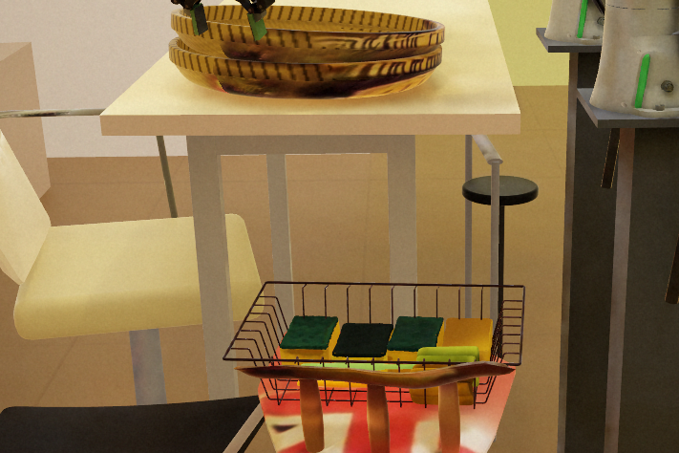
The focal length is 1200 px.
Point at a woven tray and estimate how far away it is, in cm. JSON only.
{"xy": [324, 85], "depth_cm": 172.4}
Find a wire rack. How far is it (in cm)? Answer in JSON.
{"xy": [521, 329], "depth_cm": 156.7}
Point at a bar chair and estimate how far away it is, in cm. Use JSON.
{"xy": [319, 430], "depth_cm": 141.3}
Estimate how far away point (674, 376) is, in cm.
185.2
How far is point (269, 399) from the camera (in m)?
1.566
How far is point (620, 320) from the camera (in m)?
1.847
